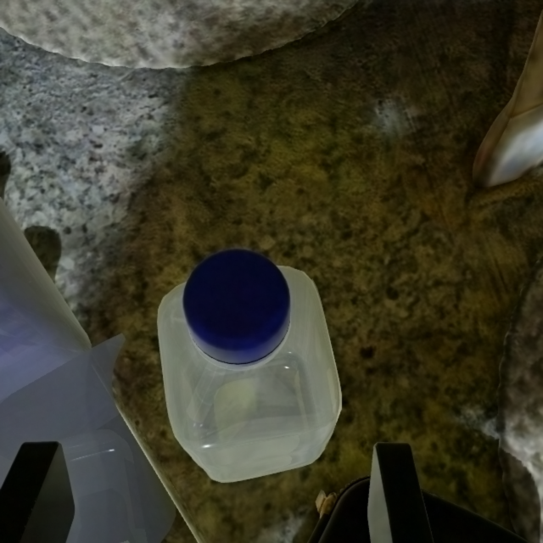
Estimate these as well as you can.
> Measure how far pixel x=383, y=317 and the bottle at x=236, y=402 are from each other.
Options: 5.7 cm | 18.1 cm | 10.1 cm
18.1 cm
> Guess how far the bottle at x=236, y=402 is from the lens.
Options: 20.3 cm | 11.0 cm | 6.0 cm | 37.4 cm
20.3 cm
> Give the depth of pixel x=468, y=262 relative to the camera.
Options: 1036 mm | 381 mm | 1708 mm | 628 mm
381 mm
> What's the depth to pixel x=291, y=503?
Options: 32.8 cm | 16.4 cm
32.8 cm
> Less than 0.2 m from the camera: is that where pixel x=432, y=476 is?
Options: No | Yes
No
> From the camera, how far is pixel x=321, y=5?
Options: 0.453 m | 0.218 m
0.453 m
